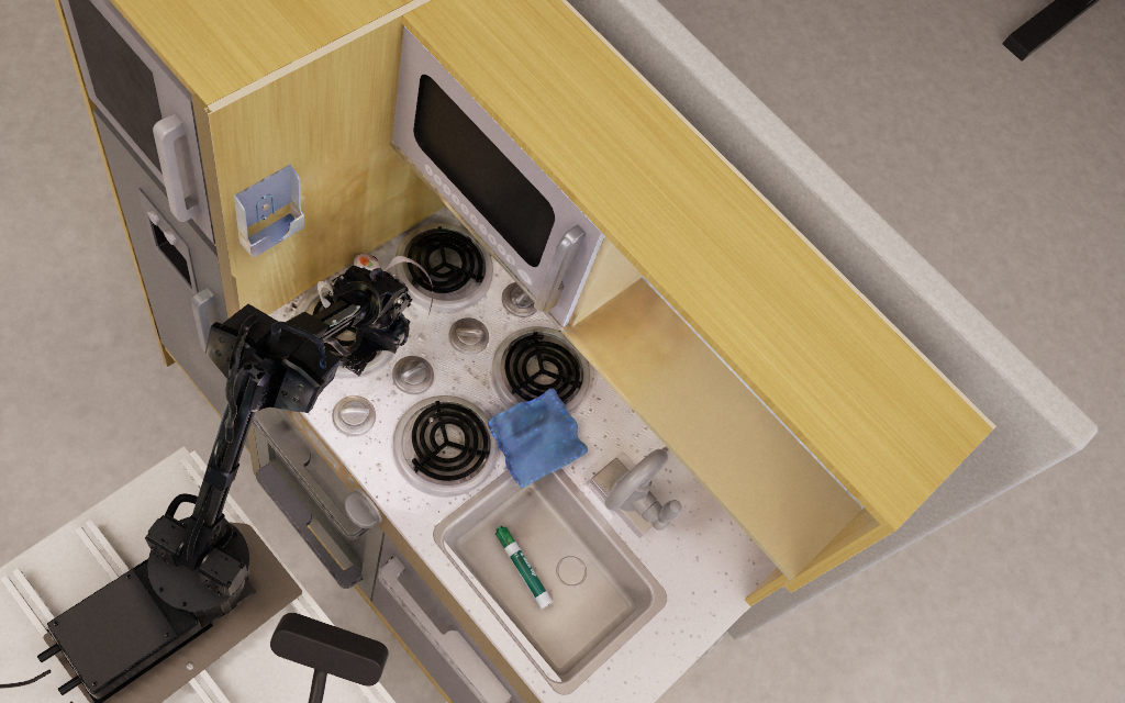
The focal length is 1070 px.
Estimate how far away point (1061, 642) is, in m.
2.088
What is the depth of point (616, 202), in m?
1.026
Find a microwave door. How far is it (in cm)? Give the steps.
Location: (546, 222)
Opposite edges: (397, 91), (583, 285)
Span in the image = √((583 − 397)² + (285 − 91)²) = 269 px
Real span ≈ 30.4 cm
Depth = focal length × real span / span in the image = 1070 × 30.4 / 269 = 120.9 cm
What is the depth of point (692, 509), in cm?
139.4
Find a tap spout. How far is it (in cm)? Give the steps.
Location: (646, 475)
Opposite edges: (608, 508), (665, 451)
Span in the image = √((665 − 608)² + (508 − 451)²) = 81 px
Real span ≈ 9.3 cm
Depth = focal length × real span / span in the image = 1070 × 9.3 / 81 = 122.9 cm
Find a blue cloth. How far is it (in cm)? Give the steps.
Location: (528, 437)
Opposite edges: (504, 453), (574, 418)
Span in the image = √((574 − 504)² + (453 − 418)²) = 78 px
Real span ≈ 10.4 cm
Depth = focal length × real span / span in the image = 1070 × 10.4 / 78 = 142.7 cm
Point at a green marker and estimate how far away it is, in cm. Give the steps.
Location: (522, 569)
Opposite edges: (509, 544), (547, 606)
Span in the image = √((547 − 509)² + (606 − 544)²) = 73 px
Real span ≈ 9.2 cm
Depth = focal length × real span / span in the image = 1070 × 9.2 / 73 = 134.8 cm
